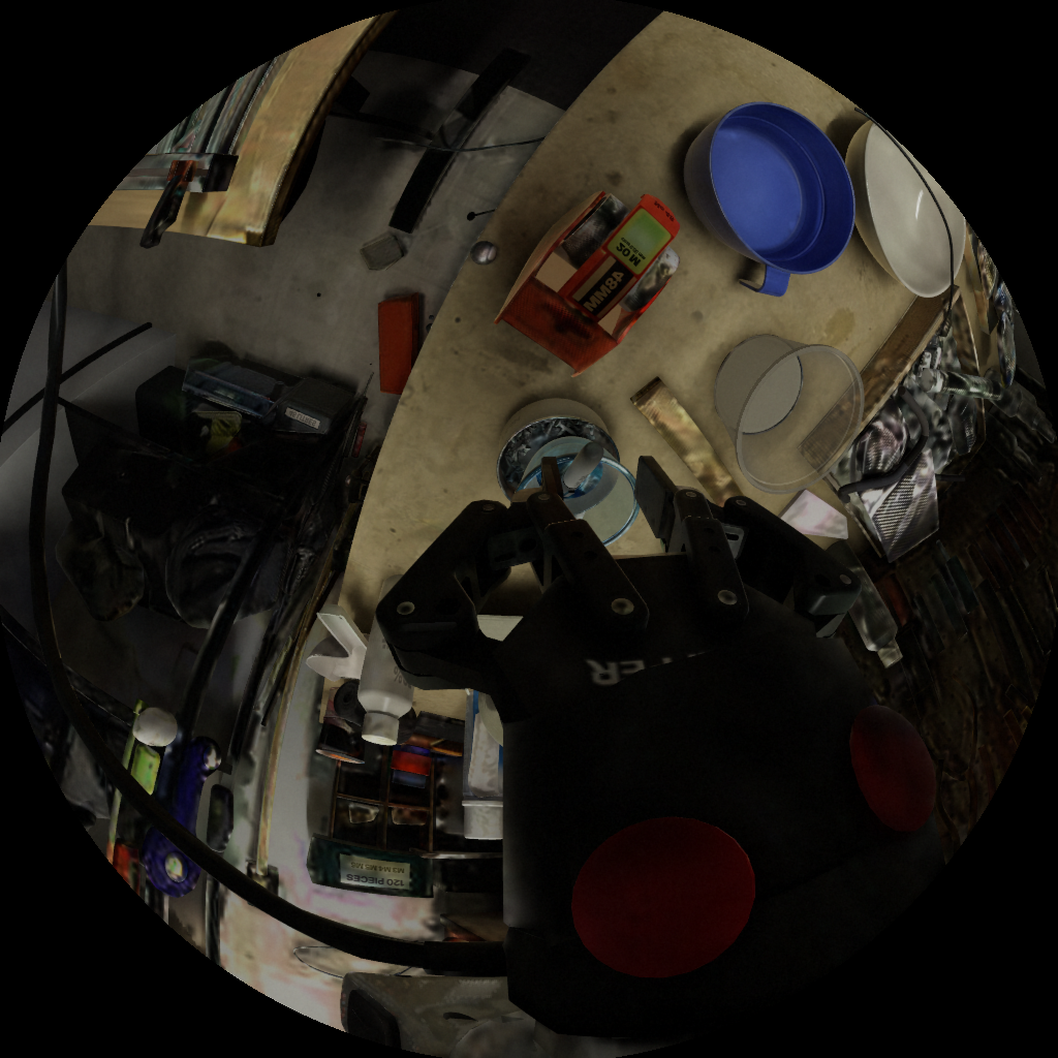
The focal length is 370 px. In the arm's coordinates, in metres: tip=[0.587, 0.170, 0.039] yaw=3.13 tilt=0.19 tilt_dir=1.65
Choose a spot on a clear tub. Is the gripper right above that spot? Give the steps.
Clear tub: pixel (777, 427)
Spot straight below the gripper: (594, 468)
Offset right in the picture ≈ 0.182 m
Offset up in the picture ≈ -0.021 m (measured parallel to the ground, though from here the point appears above the landing spot)
Picture right, in the arm's axes = (cos(yaw), sin(yaw)) = (cos(3.13), sin(3.13)) = (-1.000, 0.012)
Picture up, in the arm's axes = (-sin(yaw), cos(yaw)) = (-0.012, -1.000)
Move = offset right * picture right + offset up * picture up = 0.182 * (-1.000, 0.012) + (-0.021) * (-0.012, -1.000) = (-0.182, 0.023) m
Target = tip + move = (0.587, 0.170) + (-0.182, 0.023) = (0.405, 0.193) m
Length of the move = sqrt((-0.182)^2 + 0.023^2) = 0.183 m
Lined up (within 0.02 m)? 0.183 >= 0.02, so no
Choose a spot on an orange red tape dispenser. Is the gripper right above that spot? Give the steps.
Orange red tape dispenser: pixel (573, 266)
Spot straight below the gripper: (594, 468)
Offset right in the picture ≈ -0.004 m
Offset up in the picture ≈ 0.087 m
Picture right, in the arm's axes = (cos(yaw), sin(yaw)) = (cos(3.13), sin(3.13)) = (-1.000, 0.012)
Picture up, in the arm's axes = (-sin(yaw), cos(yaw)) = (-0.012, -1.000)
Move = offset right * picture right + offset up * picture up = -0.004 * (-1.000, 0.012) + 0.087 * (-0.012, -1.000) = (0.003, -0.087) m
Target = tip + move = (0.587, 0.170) + (0.003, -0.087) = (0.590, 0.083) m
Length of the move = sqrt(0.003^2 + (-0.087)^2) = 0.087 m
Lined up (within 0.02 m)? 0.087 >= 0.02, so no
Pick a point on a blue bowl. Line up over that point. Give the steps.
Blue bowl: pixel (732, 178)
Spot straight below the gripper: (594, 468)
Offset right in the picture ≈ 0.101 m
Offset up in the picture ≈ 0.162 m
Picture right, in the arm's axes = (cos(yaw), sin(yaw)) = (cos(3.13), sin(3.13)) = (-1.000, 0.012)
Picture up, in the arm's axes = (-sin(yaw), cos(yaw)) = (-0.012, -1.000)
Move = offset right * picture right + offset up * picture up = 0.101 * (-1.000, 0.012) + 0.162 * (-0.012, -1.000) = (-0.103, -0.161) m
Target = tip + move = (0.587, 0.170) + (-0.103, -0.161) = (0.484, 0.009) m
Length of the move = sqrt((-0.103)^2 + (-0.161)^2) = 0.191 m
Lined up before the move (within 0.02 m)? 0.191 >= 0.02, so no
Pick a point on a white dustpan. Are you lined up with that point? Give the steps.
White dustpan: pixel (347, 640)
Spot straight below the gripper: (594, 468)
Offset right in the picture ≈ -0.246 m
Offset up in the picture ≈ -0.253 m
Picture right, in the arm's axes = (cos(yaw), sin(yaw)) = (cos(3.13), sin(3.13)) = (-1.000, 0.012)
Picture up, in the arm's axes = (-sin(yaw), cos(yaw)) = (-0.012, -1.000)
Move = offset right * picture right + offset up * picture up = -0.246 * (-1.000, 0.012) + (-0.253) * (-0.012, -1.000) = (0.249, 0.250) m
Target = tip + move = (0.587, 0.170) + (0.249, 0.250) = (0.836, 0.420) m
Length of the move = sqrt(0.249^2 + 0.250^2) = 0.353 m
Lined up (within 0.02 m)? 0.353 >= 0.02, so no
